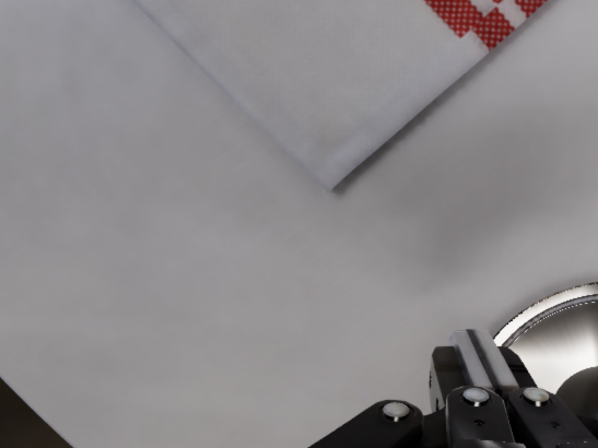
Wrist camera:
In the real scene, the point at (336, 70) and the point at (33, 435) are separated by 1.168 m, point to point.
The distance from the camera to the point at (129, 263) is 0.205 m.
The distance from the camera to the point at (164, 71) comes out to 0.189 m.
Taking depth into account, the point at (129, 263) and the point at (74, 23) are 0.079 m apart.
When the point at (440, 304) and the point at (537, 411) are compared by distance to the camera, the closer is the point at (537, 411).
The point at (537, 411) and the point at (440, 304) sit about 0.085 m from each other.
